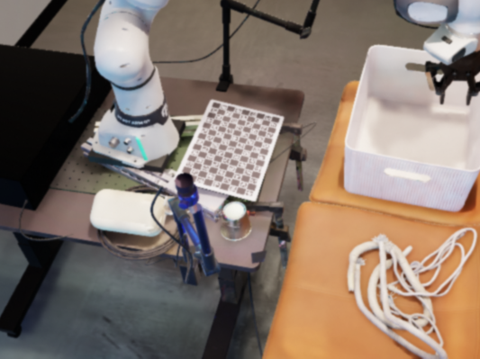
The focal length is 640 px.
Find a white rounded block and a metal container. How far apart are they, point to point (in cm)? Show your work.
White rounded block: at (108, 210), depth: about 146.2 cm
Metal container: at (236, 222), depth: about 144.3 cm
Difference in the image plane: about 29.1 cm
Depth difference = 146.2 - 144.3 = 1.9 cm
Straight-line distance = sqrt(difference in the image plane^2 + depth difference^2) = sqrt(29.1^2 + 1.9^2) = 29.2 cm
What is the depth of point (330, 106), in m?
2.80
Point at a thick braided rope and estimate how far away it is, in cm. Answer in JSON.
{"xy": [384, 255], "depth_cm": 139.0}
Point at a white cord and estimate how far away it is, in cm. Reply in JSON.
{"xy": [432, 321], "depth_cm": 131.4}
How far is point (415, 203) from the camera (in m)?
1.49
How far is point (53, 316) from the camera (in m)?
2.26
